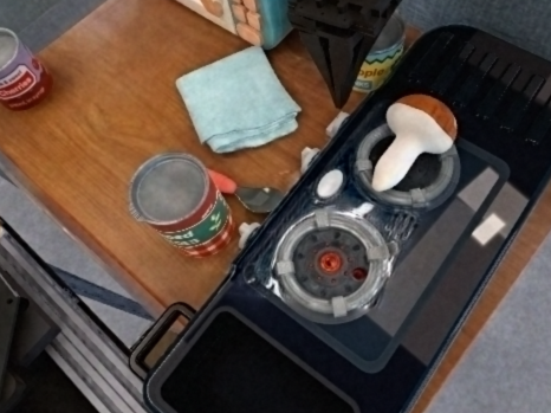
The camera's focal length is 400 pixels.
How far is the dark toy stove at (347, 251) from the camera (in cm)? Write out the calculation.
Real size ≈ 17.3 cm
Opposite edges: (274, 207), (464, 322)
Size in pixels = sqrt((464 - 274)^2 + (322 - 207)^2) = 222 px
Distance from the camera = focal length * real size / size in pixels = 400 * 17.3 / 222 = 31.2 cm
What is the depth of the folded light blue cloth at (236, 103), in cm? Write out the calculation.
Real size ≈ 10.4 cm
Opposite edges: (192, 122), (281, 85)
Size in pixels = sqrt((281 - 192)^2 + (122 - 85)^2) = 96 px
Distance from the camera = focal length * real size / size in pixels = 400 * 10.4 / 96 = 43.3 cm
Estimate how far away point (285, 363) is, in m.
0.330
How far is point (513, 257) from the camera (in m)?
0.362
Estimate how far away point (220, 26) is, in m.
0.491
